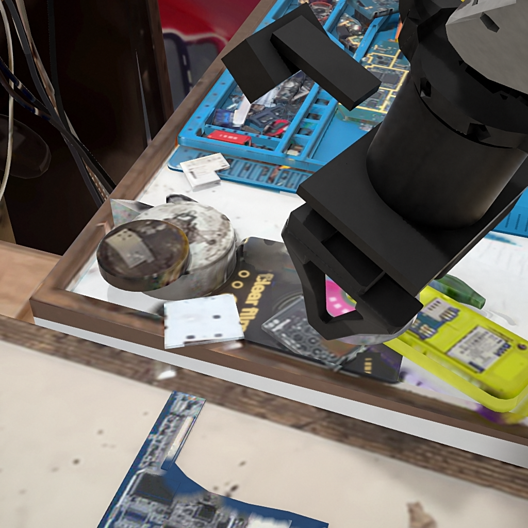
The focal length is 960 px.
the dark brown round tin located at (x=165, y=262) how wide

Something like 2.0 inches.

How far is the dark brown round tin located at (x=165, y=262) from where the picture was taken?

Around 21.0 inches.

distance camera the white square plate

I'd say 20.6 inches.

